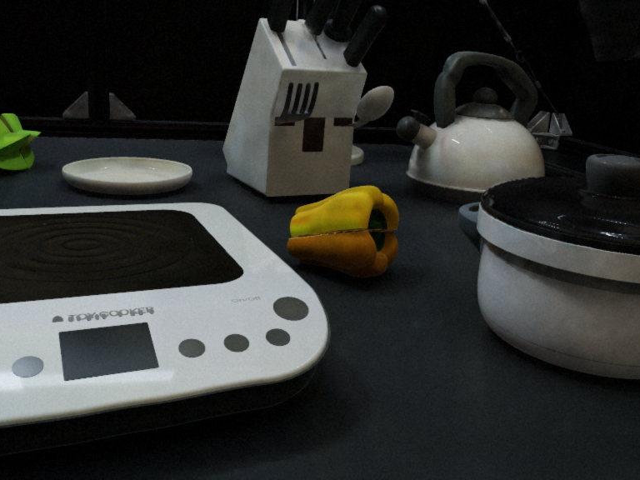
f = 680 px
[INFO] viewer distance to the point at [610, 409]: 25.2cm
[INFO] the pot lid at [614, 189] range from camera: 28.5cm
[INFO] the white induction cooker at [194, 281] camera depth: 25.8cm
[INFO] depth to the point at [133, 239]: 30.3cm
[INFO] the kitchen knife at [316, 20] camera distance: 50.8cm
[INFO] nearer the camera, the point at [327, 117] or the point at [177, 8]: the point at [327, 117]
